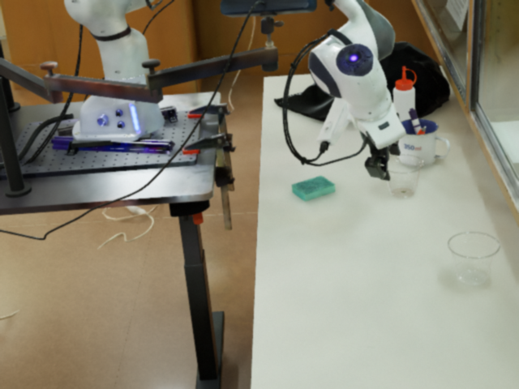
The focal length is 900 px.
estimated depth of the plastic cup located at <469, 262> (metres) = 1.66
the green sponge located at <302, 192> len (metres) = 0.09
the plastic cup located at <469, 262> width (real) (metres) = 0.08
